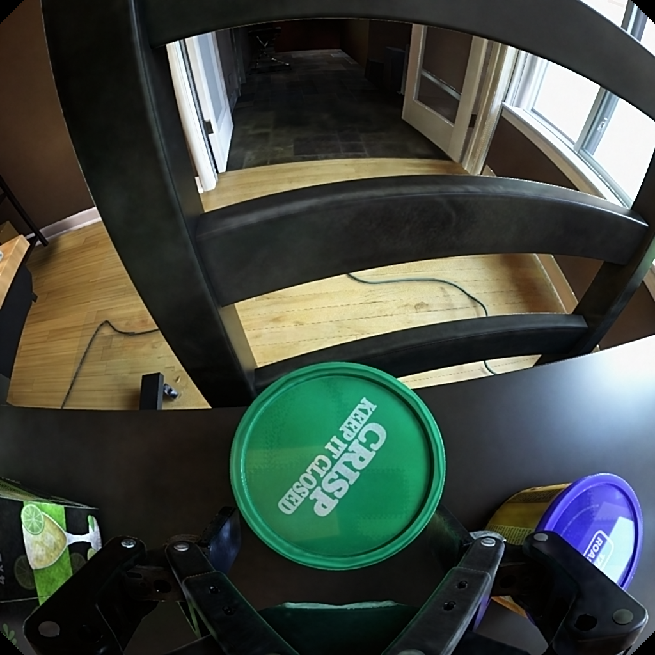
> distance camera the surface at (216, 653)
35 mm
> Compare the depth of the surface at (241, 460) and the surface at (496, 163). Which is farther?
The surface at (496, 163)
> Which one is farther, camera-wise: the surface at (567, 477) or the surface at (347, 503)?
The surface at (567, 477)
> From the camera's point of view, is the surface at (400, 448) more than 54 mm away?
Yes
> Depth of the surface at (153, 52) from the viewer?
65 mm
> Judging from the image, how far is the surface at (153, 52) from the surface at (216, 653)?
172 mm
